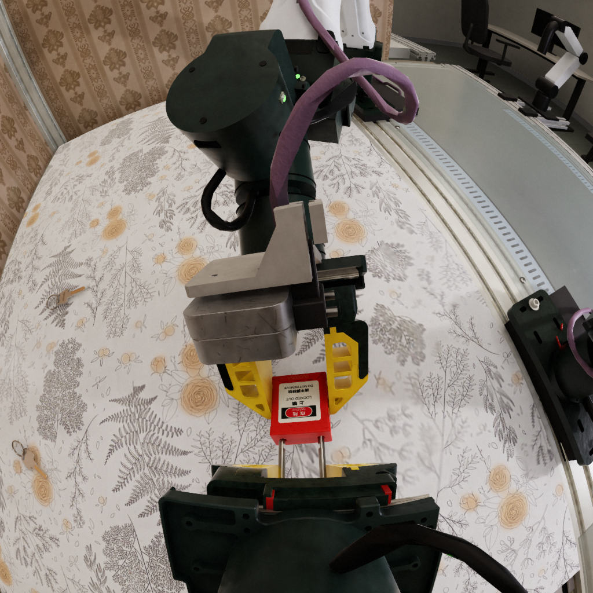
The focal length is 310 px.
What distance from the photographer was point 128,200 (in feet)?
1.399

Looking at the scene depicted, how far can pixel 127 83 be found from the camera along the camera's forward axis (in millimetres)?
593

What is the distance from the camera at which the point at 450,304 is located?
1.004 feet

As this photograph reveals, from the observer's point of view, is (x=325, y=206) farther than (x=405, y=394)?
Yes

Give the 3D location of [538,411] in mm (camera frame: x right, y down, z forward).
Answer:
(255, 121, 236)

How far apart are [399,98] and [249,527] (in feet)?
2.299

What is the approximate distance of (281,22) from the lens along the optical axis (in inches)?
6.51

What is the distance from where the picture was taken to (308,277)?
0.368 feet

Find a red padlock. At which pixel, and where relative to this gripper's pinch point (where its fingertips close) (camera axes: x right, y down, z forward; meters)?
[292,393], offset (-0.007, -0.049, 0.025)

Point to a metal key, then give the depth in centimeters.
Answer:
(32, 462), 22.4 centimeters

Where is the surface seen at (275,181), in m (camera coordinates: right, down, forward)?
(-0.007, -0.042, 0.106)

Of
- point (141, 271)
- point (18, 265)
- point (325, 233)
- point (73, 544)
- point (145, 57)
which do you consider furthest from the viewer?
point (145, 57)

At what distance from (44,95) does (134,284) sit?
74.1cm

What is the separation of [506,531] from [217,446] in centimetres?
29.3

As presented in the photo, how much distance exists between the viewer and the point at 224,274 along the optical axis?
0.402ft

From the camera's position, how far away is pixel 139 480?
0.750 ft

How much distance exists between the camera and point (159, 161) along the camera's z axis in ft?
1.557

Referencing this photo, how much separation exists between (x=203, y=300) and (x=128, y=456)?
0.765 feet

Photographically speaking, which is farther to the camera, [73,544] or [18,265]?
[18,265]
